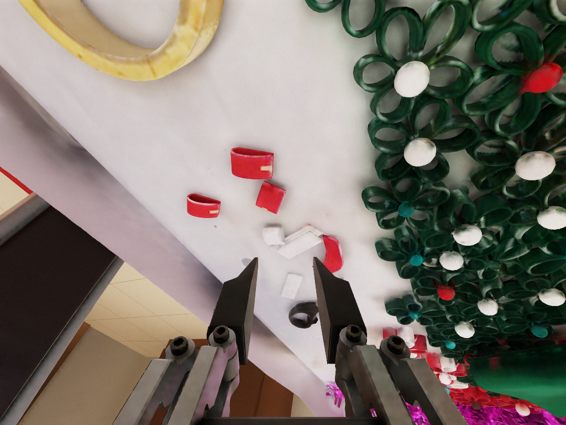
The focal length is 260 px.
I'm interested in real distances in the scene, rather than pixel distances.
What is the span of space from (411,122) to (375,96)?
0.023 metres

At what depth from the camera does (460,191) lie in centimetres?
14.8

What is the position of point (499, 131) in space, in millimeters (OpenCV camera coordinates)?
(100, -38, 119)

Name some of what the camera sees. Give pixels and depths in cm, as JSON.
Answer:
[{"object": "flower", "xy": [408, 76], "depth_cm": 10.1}, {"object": "yellow tape roll", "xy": [189, 27], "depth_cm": 10.6}]

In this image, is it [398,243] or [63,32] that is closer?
[63,32]

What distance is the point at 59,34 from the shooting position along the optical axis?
0.117 meters

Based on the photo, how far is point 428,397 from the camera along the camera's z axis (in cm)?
6.3

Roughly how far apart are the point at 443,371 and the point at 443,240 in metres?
0.229

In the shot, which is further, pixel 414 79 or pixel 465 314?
pixel 465 314

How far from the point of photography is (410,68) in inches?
3.96

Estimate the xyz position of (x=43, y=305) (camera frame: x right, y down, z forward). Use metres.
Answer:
(-0.389, 0.152, 0.418)

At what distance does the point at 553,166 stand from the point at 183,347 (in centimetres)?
17.0

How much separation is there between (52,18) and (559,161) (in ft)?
0.820

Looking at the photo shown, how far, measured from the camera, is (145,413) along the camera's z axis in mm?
60

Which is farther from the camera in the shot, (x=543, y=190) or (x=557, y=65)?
(x=543, y=190)

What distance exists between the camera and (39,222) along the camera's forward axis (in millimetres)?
449

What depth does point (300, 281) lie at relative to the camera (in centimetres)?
25.3

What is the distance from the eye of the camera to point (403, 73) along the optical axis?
0.102 metres
